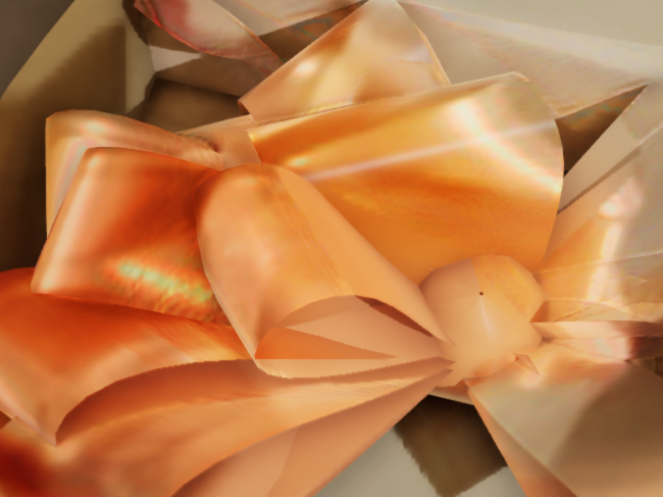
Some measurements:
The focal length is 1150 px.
Query: which one closer to camera, the surface at (216, 133) or the orange ribbon bow at pixel (145, 436)?
Result: The orange ribbon bow at pixel (145, 436), by the look of it.
Query: Estimate how far from the lens the surface at (522, 458) is. A rough figure will do.
Result: About 0.17 meters.
Query: What's the range from the camera to the surface at (316, 474)? A rough figure will do.
Result: The depth is 0.16 meters.
Query: How far does the camera sit from the surface at (101, 342)? A rough figure will do.
Result: Maybe 0.14 meters.
Query: Could you estimate how far the surface at (263, 34) is from the camera? A rough figure will do.
Result: Maybe 0.19 meters.
